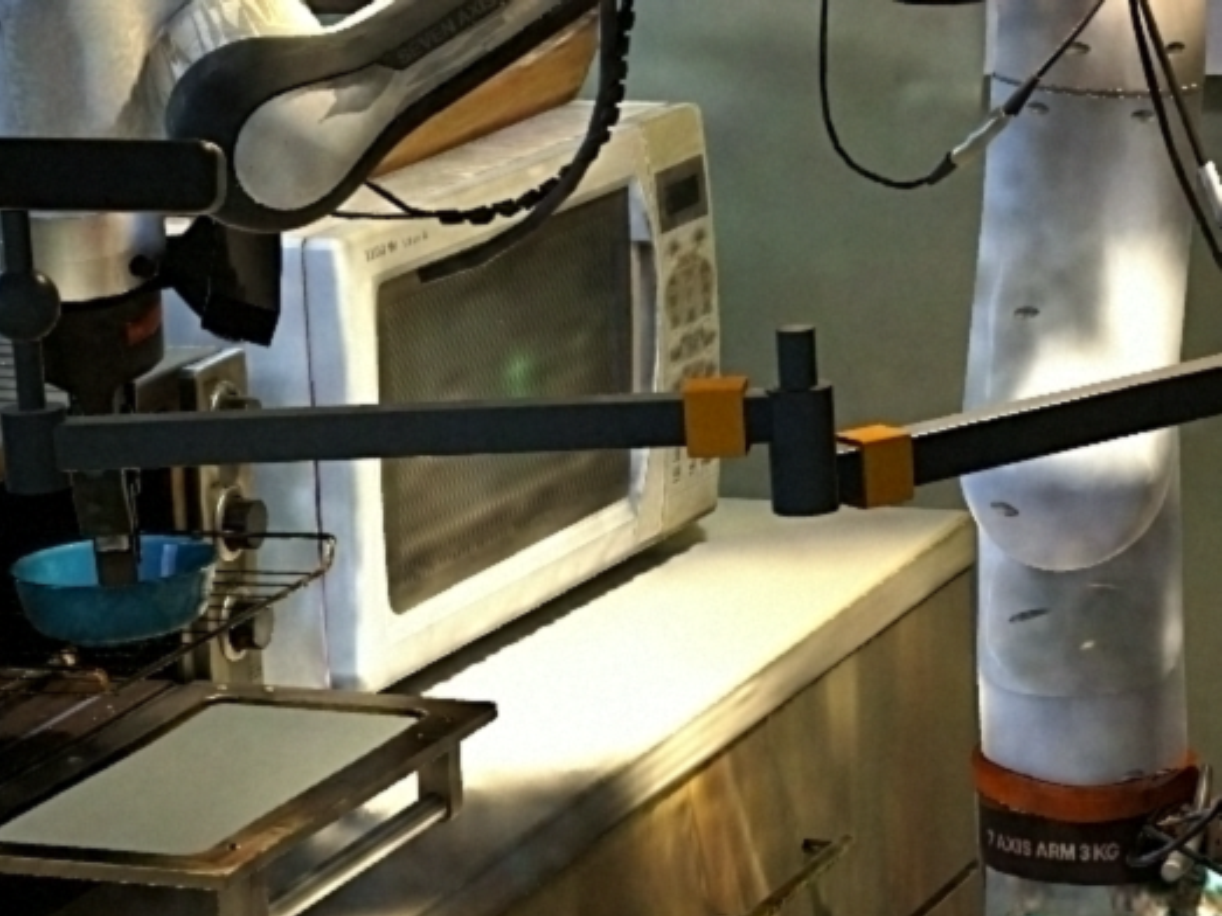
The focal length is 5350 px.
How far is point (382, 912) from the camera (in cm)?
288.8
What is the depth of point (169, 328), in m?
3.231
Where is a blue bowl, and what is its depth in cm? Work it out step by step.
Position in the image: (167, 564)
Edges: (21, 600), (212, 583)
Size in pixels = sqrt((212 - 21)^2 + (600 - 583)^2) = 192 px
Real size ≈ 10.3 cm
Distance = focal length * real size / size in pixels = 5350 * 10.3 / 192 = 287.0 cm
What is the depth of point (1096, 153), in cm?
275.7
